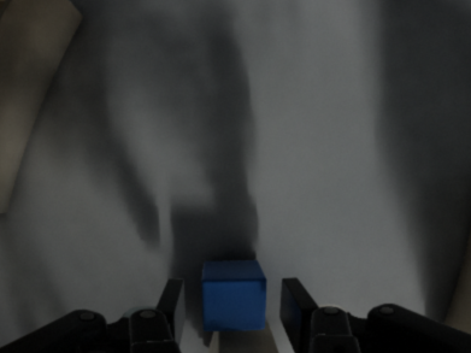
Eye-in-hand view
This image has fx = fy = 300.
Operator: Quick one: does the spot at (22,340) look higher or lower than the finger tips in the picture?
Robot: lower
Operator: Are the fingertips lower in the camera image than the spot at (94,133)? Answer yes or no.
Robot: yes
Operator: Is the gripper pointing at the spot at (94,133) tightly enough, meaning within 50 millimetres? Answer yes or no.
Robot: no
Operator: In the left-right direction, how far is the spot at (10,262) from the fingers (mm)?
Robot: left 142
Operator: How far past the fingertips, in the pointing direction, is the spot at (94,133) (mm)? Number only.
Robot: 23
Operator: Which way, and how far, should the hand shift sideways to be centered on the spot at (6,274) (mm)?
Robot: left 147
